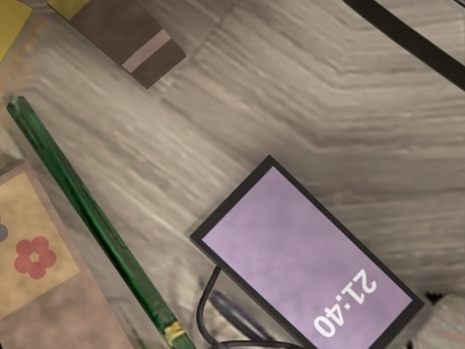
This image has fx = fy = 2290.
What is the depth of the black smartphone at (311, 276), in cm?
165.2
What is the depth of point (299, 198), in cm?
163.8
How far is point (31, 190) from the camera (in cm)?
163.2
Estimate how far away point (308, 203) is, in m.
1.637
